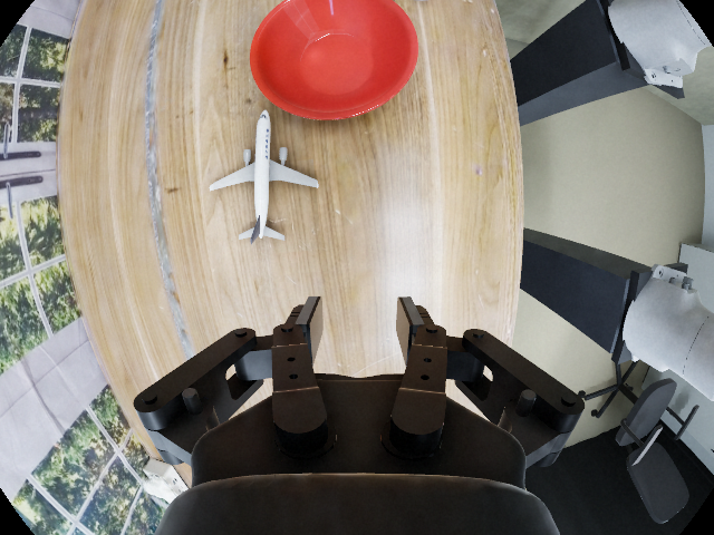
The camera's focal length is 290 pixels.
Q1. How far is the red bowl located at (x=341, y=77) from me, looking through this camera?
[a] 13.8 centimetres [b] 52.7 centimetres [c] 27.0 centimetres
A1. c

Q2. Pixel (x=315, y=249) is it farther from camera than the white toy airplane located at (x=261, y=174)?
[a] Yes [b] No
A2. a

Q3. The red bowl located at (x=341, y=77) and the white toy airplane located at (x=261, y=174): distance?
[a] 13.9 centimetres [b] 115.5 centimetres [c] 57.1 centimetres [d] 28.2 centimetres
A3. a

